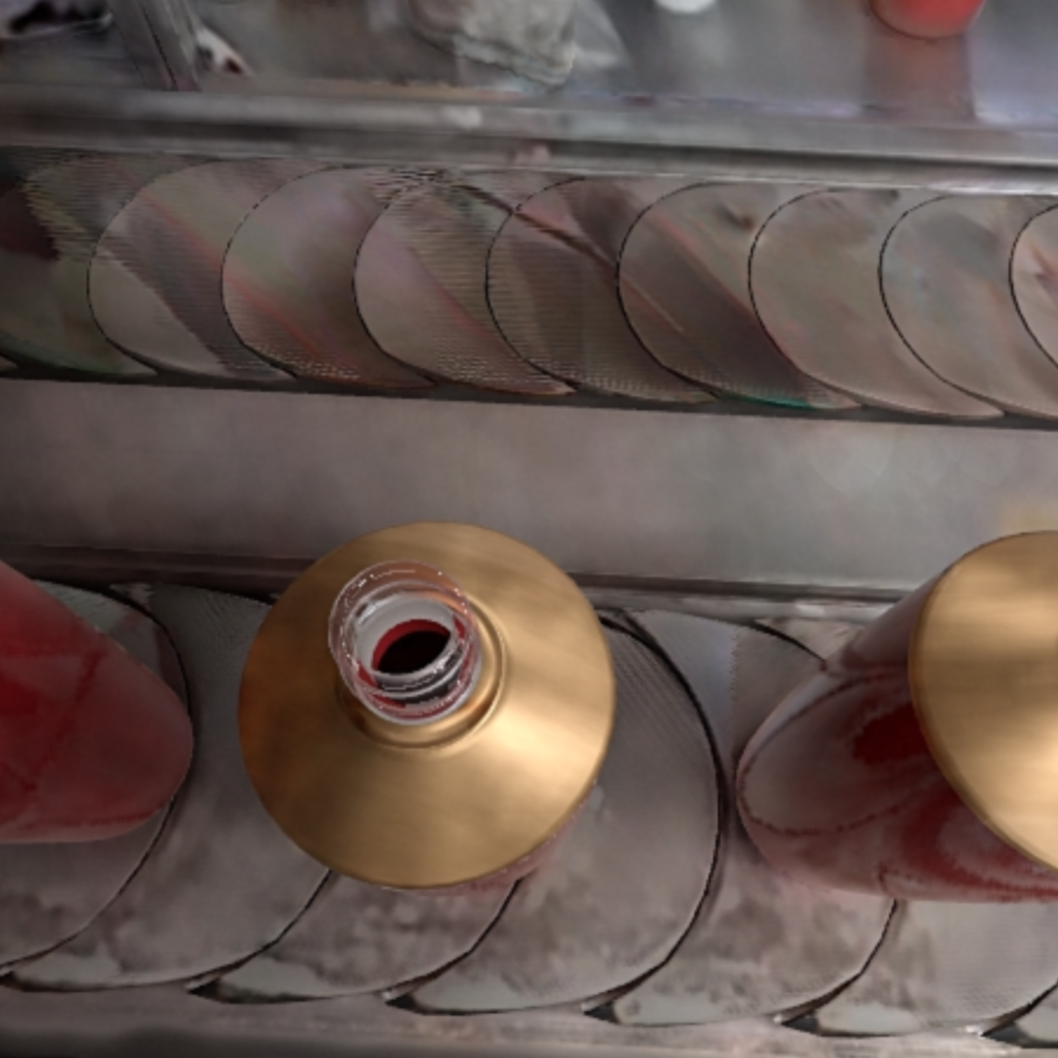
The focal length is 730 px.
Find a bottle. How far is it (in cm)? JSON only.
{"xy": [411, 653], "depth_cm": 20.6}
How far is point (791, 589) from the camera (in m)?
0.342
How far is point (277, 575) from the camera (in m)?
0.358
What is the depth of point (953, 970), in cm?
28.5
